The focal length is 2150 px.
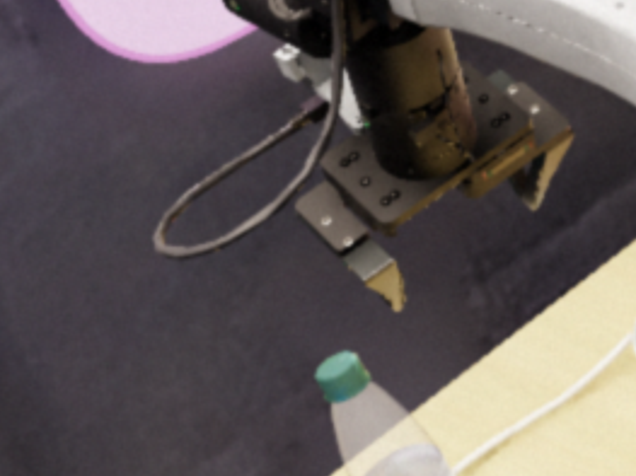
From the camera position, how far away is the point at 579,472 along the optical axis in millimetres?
1567

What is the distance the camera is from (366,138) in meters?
1.174

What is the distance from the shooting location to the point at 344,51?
1.042 m

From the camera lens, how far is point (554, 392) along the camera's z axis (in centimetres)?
168.2

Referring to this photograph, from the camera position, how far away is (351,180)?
115.9cm

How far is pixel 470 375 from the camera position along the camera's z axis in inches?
69.94

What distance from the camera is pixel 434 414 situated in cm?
175.2
